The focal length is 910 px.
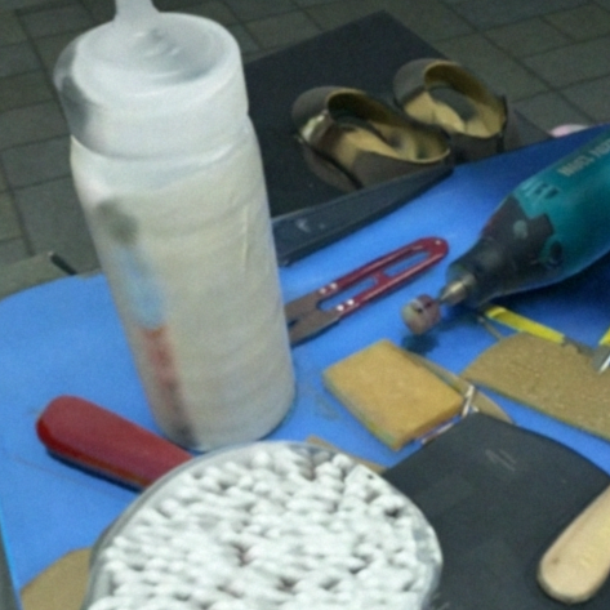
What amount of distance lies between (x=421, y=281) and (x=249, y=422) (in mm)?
133

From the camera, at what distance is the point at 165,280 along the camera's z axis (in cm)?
32.1

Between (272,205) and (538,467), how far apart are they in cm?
50.4

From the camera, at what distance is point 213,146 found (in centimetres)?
30.3

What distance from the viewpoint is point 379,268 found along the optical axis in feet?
1.517

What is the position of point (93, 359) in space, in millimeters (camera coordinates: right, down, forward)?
(-99, 26, 434)

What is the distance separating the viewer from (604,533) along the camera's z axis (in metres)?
0.322

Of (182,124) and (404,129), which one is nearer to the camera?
(182,124)

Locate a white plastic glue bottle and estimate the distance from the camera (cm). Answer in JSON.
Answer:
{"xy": [204, 369], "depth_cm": 34.9}

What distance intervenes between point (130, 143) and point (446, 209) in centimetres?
24.1

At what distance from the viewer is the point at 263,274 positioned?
1.128 ft

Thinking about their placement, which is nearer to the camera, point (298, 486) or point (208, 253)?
point (298, 486)

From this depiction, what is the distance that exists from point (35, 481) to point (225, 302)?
12.1 centimetres

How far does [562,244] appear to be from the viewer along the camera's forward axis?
1.363 ft

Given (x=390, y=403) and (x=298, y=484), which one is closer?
(x=298, y=484)

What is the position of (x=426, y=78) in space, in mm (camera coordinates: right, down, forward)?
(129, -237, 993)

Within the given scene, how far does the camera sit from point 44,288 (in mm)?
471

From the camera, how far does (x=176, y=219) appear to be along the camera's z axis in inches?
12.04
